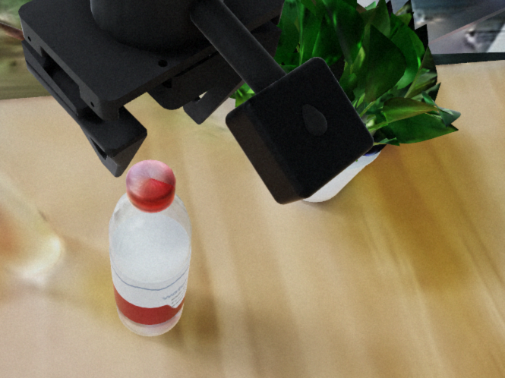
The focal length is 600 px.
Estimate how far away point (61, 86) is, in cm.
26.0
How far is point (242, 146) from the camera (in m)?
0.227
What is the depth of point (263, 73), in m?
0.222
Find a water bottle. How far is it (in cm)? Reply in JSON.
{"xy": [159, 263], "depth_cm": 42.5}
